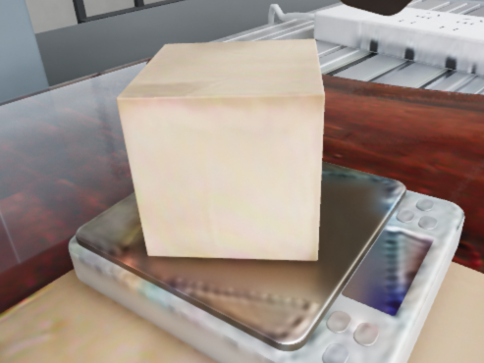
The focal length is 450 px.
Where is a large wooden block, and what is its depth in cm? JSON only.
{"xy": [230, 155], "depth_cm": 13.6}
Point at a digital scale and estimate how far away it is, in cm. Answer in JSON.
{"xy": [387, 243], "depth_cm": 16.4}
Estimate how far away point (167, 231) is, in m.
0.15
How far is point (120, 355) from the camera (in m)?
0.15
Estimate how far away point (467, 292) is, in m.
0.17
